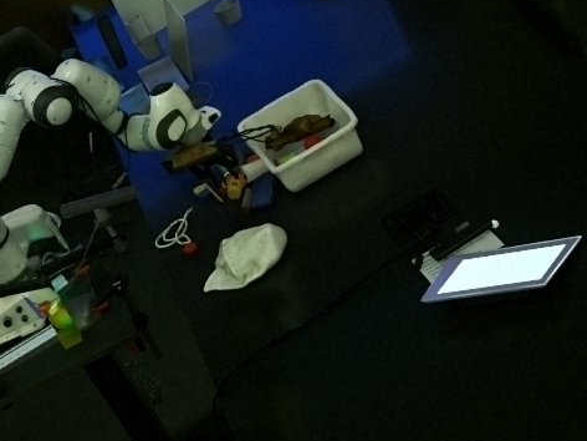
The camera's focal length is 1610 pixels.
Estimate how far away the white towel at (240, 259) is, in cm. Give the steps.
Actual size ≈ 21.7 cm
Edges: (211, 274), (287, 236)
Size in pixels = sqrt((287 - 211)^2 + (274 - 236)^2) = 85 px
Depth = focal length * actual size / size in pixels = 1610 * 21.7 / 85 = 411.0 cm
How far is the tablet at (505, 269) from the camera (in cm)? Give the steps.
Actual size ≈ 30.5 cm
Edges: (432, 282), (565, 260)
Size in pixels = sqrt((565 - 432)^2 + (282 - 260)^2) = 135 px
Depth = focal length * actual size / size in pixels = 1610 * 30.5 / 135 = 363.7 cm
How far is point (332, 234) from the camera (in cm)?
404.9
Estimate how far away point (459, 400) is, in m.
3.326
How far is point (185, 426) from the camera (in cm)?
500.5
